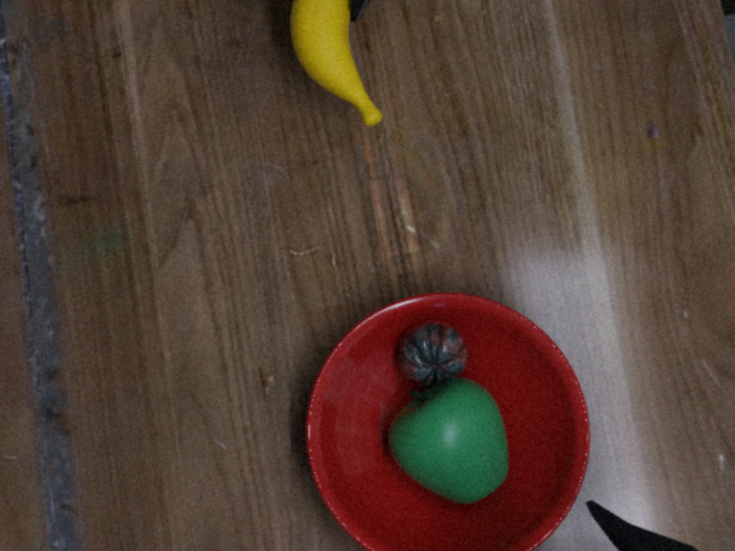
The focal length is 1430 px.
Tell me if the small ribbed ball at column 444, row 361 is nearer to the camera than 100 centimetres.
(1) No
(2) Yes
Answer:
(2)
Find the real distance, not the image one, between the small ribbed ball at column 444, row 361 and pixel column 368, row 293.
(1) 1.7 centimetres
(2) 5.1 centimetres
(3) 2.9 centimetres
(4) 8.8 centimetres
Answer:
(4)
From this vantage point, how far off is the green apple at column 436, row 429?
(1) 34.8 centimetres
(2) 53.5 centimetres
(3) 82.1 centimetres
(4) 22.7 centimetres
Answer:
(3)
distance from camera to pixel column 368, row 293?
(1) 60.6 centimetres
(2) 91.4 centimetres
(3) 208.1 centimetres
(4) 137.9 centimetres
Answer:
(2)
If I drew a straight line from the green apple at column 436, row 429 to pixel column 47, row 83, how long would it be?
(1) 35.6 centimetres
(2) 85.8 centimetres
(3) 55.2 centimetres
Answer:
(1)
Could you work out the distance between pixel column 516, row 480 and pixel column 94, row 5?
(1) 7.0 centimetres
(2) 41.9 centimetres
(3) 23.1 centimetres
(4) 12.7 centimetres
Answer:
(2)
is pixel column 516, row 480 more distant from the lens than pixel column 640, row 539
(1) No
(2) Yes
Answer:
(2)
